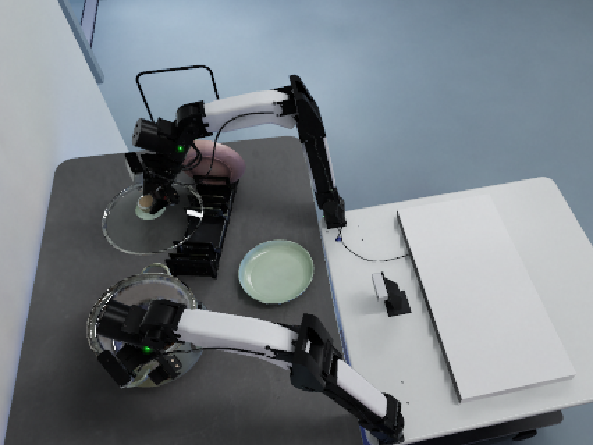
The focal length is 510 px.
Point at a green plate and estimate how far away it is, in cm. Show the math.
Pixel: (283, 260)
Edges: (250, 296), (301, 246)
Size in the image = sqrt((301 - 250)**2 + (296 - 246)**2) = 71 px
True size ~ 19.5 cm
Depth = focal length * true size / size in the image = 510 * 19.5 / 71 = 140.1 cm
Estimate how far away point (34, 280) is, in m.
1.365
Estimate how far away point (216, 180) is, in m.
1.481
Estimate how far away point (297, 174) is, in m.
1.580
